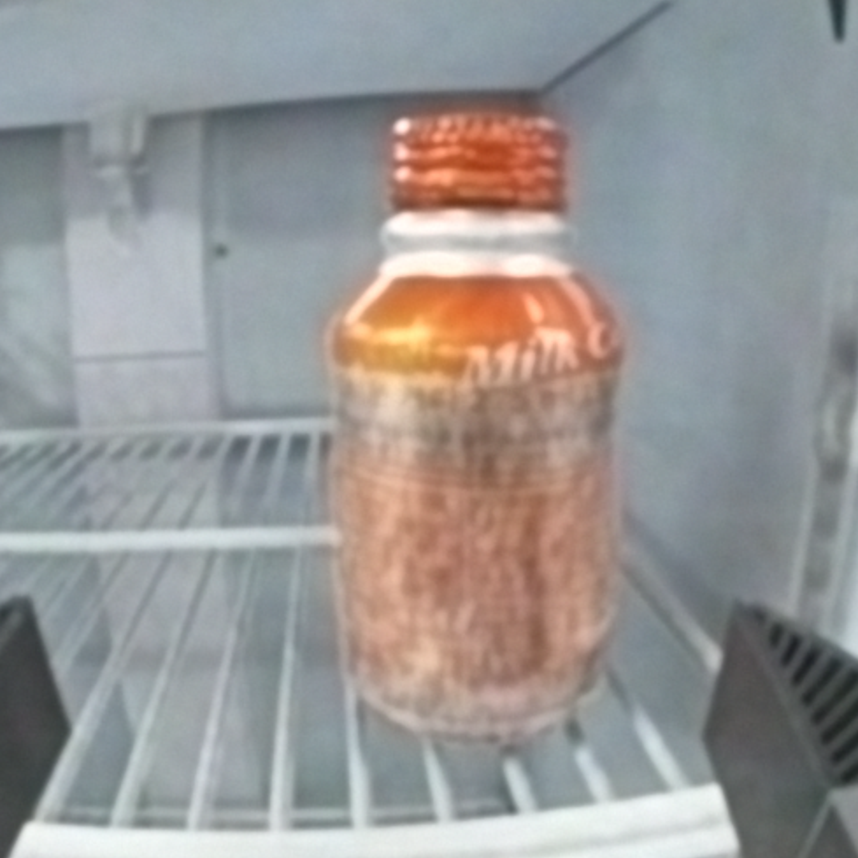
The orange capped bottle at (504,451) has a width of 5.9 cm.
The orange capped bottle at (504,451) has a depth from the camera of 13.8 cm.
